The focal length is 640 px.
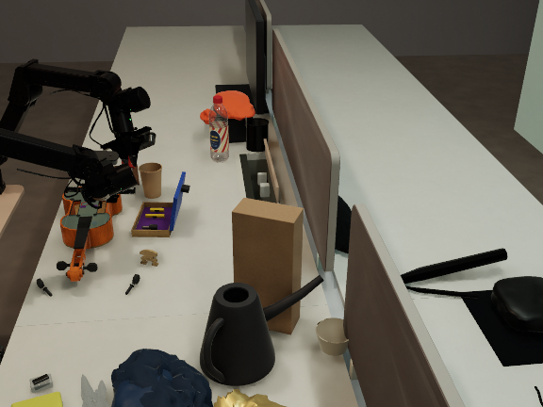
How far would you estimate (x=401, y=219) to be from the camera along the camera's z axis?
1869 millimetres

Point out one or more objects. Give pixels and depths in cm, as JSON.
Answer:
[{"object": "brown paper cup", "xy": [151, 172], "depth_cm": 192.3}, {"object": "clear water bottle", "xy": [218, 150], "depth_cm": 217.9}, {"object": "black pen holder", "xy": [256, 138], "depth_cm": 226.0}, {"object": "black watering can", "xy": [232, 356], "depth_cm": 125.3}, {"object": "case", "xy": [170, 208], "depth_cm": 190.9}]

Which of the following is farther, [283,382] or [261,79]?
[261,79]

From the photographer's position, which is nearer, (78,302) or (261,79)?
(78,302)

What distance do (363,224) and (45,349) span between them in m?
0.736

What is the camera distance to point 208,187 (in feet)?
6.722

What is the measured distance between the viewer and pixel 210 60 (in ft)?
10.836

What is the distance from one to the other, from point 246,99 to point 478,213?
0.948m

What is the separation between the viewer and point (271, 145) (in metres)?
2.345

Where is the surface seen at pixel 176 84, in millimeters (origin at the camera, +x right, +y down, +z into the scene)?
(-436, -550, 2959)

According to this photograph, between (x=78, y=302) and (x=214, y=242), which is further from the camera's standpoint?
(x=214, y=242)

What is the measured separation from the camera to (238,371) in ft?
4.141

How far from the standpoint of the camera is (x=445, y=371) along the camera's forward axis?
2.708ft

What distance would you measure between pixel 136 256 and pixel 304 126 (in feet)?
1.915

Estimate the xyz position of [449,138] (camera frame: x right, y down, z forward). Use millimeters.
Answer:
(678, -246, 2413)

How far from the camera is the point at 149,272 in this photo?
5.343 ft

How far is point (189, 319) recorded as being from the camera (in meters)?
1.464

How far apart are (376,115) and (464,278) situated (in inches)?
45.76
